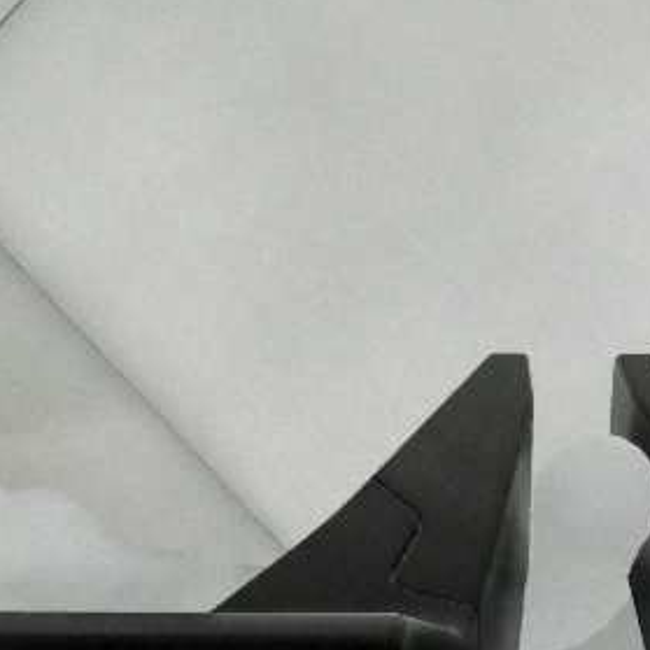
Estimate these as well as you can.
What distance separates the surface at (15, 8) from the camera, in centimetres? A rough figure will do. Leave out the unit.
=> 35
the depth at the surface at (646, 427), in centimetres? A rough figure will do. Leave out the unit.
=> 9
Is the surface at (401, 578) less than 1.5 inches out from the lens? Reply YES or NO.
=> NO
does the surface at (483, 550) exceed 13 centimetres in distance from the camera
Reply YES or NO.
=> NO
